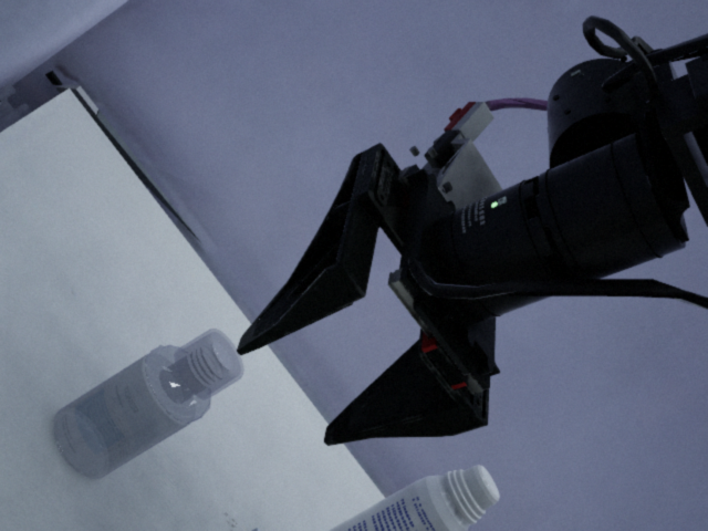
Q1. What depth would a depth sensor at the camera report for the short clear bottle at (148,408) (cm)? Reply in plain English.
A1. Roughly 48.7 cm from the viewpoint.

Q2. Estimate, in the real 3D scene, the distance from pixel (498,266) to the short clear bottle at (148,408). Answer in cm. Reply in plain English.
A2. 19.9 cm or so.

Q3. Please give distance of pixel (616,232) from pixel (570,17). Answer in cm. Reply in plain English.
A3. Approximately 46.4 cm.

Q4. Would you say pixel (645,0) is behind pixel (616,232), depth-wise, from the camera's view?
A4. Yes.

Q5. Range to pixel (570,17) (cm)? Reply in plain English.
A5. The camera is 81.7 cm from pixel (570,17).

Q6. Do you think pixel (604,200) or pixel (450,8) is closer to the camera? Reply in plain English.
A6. Pixel (604,200), it seems.

